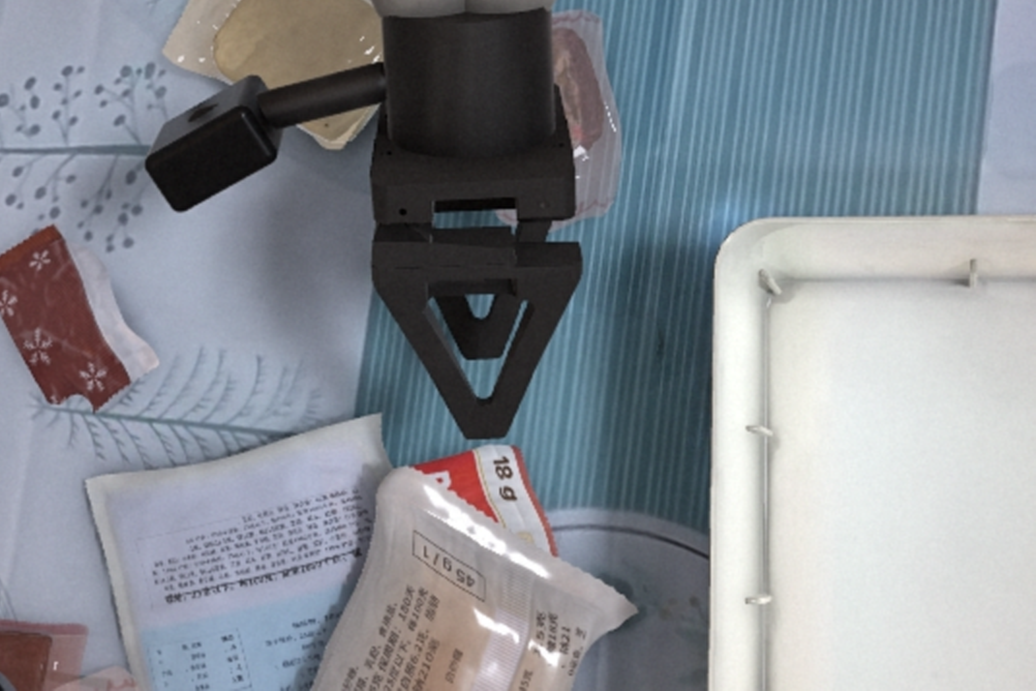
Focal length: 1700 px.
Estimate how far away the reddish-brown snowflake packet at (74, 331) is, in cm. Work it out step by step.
Real size: about 8.4 cm
Endpoints: (23, 240), (112, 397)
Size in pixels = sqrt((112 - 23)^2 + (397 - 240)^2) = 180 px
Depth = focal length * real size / size in pixels = 1700 * 8.4 / 180 = 79.3 cm
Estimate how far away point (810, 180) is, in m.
0.670
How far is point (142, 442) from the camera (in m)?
0.734
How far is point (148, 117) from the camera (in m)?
0.761
